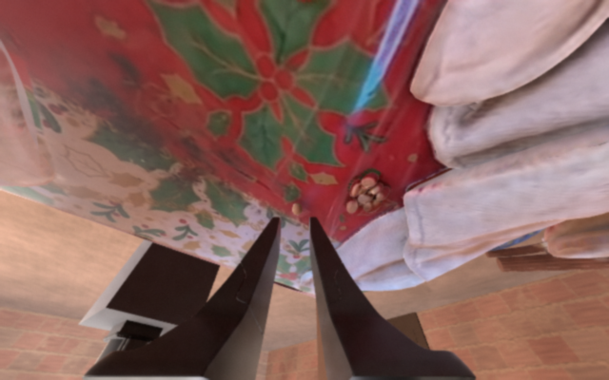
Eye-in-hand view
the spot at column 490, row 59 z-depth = 5.8 centimetres.
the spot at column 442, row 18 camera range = 6.1 centimetres.
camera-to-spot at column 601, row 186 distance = 6.7 centimetres.
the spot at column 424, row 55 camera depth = 6.7 centimetres.
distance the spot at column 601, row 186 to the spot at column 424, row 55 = 7.8 centimetres.
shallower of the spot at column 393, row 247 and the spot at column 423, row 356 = The spot at column 423, row 356.
